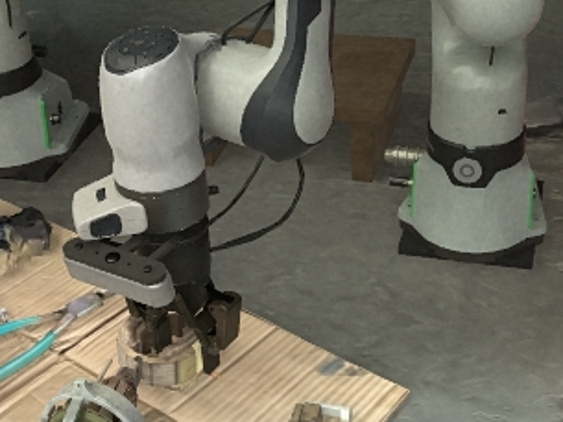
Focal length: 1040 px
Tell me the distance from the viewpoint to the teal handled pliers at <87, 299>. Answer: That's 1.24m.
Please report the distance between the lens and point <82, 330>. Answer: 1.21m, roughly.
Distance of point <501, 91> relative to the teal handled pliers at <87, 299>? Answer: Close to 0.54m.
